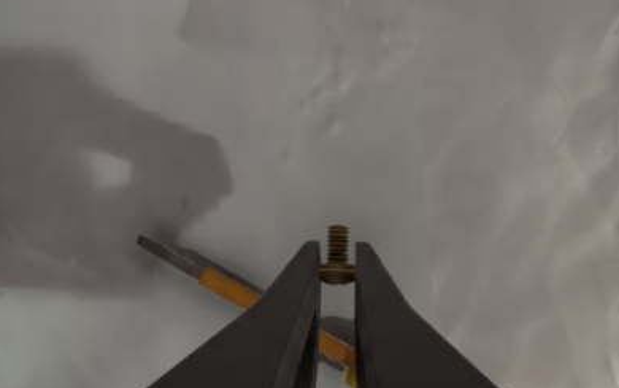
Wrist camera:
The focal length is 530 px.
how far away is the yellow-handled screwdriver seen at 213,285 from the camera in this shot
Reply in plain English. -> Estimated at 0.157 meters.
Distance from camera: which is greater, the spot at pixel 124,124 or the small brass screw seen at 342,275? Reply in plain English. -> The spot at pixel 124,124 is more distant.
Tell me if the spot at pixel 184,54 is nearer to the camera than 0.064 meters. Yes or no? -> No
what is distance of the spot at pixel 99,129 to the camera
Reply in plain English. -> Roughly 0.162 meters.
Along the viewing direction, how far away is the spot at pixel 211,197? Reply in plain English. -> 0.165 meters, roughly.
Could you work out the distance between the spot at pixel 124,124 and the yellow-handled screwdriver seen at 213,285? Reply in plain English. -> roughly 0.055 meters
